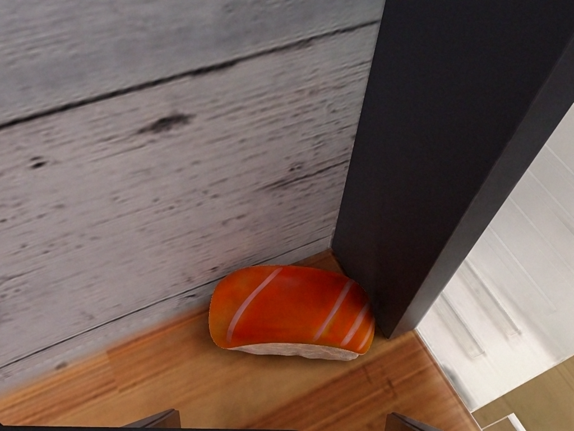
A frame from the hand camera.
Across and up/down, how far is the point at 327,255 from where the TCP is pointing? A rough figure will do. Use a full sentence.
To center the point at 327,255 on the tool axis, the gripper moves 0.02m right and 0.01m up.
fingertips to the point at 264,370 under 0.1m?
Yes
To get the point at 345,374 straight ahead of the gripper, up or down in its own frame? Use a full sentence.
In the gripper's frame, the vertical direction toward the point at 345,374 is down.
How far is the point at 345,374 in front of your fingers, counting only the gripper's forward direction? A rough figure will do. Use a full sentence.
Depth-wise, along the approach, the point at 345,374 lies in front of the fingers by 0.04m.
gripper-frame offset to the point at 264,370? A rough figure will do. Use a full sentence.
In the end effector's own frame, reaching the point at 264,370 takes a move of 0.01m left, 0.02m down and 0.04m forward.
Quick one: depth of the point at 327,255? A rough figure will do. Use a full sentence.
The range from the camera to the point at 327,255 is 0.22m.
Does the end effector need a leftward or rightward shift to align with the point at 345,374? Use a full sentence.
The point at 345,374 is positioned to the gripper's right.
